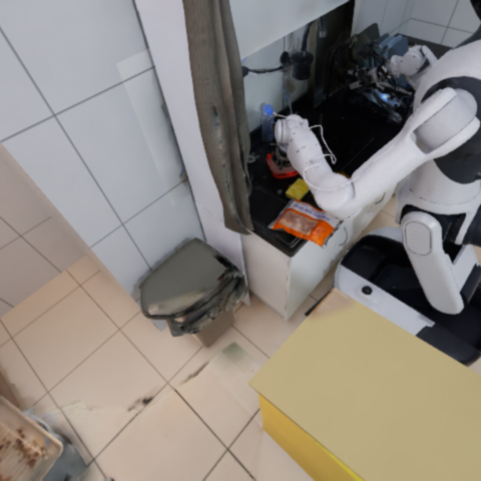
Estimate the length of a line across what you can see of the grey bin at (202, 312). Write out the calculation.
Physical size: about 36.5 cm
Opposite edges: (167, 325), (226, 257)
Apparent size = sqrt((226 - 167)^2 + (325 - 257)^2) = 90 px
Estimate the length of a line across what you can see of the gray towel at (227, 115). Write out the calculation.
Physical size: about 13.0 cm
Opposite edges: (198, 119), (246, 113)
Apparent size = sqrt((246 - 198)^2 + (119 - 113)^2) = 48 px
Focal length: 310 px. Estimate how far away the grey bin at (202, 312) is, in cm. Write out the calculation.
Depth = focal length * physical size / apparent size = 310 * 36.5 / 90 = 125.7 cm
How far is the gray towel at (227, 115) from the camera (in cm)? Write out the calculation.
Depth = focal length * physical size / apparent size = 310 * 13.0 / 48 = 84.0 cm
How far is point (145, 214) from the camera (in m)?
1.20
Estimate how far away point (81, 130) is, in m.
0.85
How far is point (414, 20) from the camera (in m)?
2.11
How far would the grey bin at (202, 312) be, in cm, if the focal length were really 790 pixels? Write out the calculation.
Depth = focal length * physical size / apparent size = 790 * 36.5 / 90 = 320.4 cm
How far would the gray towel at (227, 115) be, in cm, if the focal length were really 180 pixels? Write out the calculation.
Depth = focal length * physical size / apparent size = 180 * 13.0 / 48 = 48.8 cm
